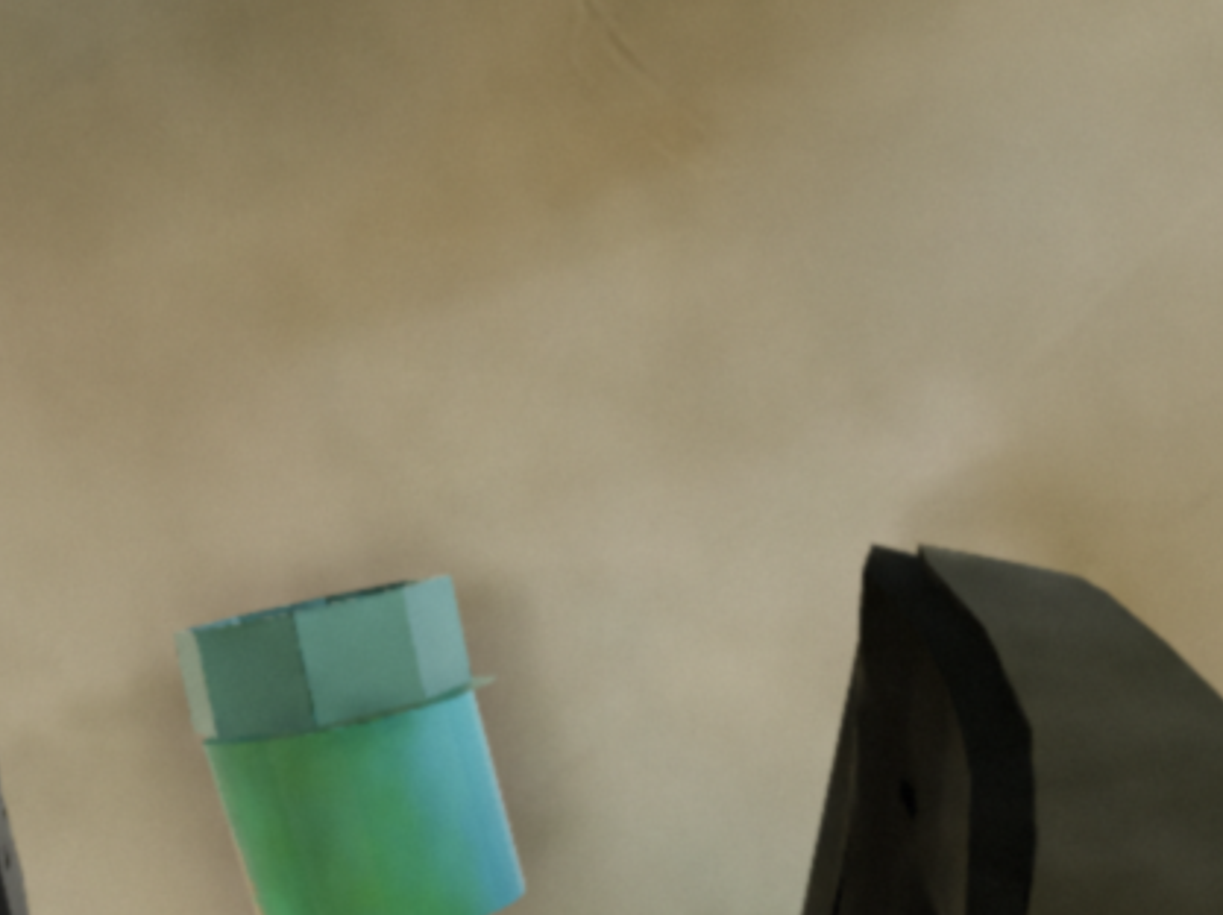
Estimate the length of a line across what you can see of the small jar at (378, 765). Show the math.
Actual size: about 2.7 cm
Opposite edges: (220, 801), (486, 742)
Size in pixels = sqrt((486 - 220)^2 + (801 - 742)^2) = 272 px
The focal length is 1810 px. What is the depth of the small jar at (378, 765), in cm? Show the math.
Distance = focal length * actual size / size in pixels = 1810 * 2.7 / 272 = 18.0 cm
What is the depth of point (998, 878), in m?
0.081
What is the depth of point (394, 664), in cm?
16.9
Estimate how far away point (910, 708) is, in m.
0.094
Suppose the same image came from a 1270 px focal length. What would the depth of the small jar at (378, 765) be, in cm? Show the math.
Distance = focal length * actual size / size in pixels = 1270 * 2.7 / 272 = 12.6 cm
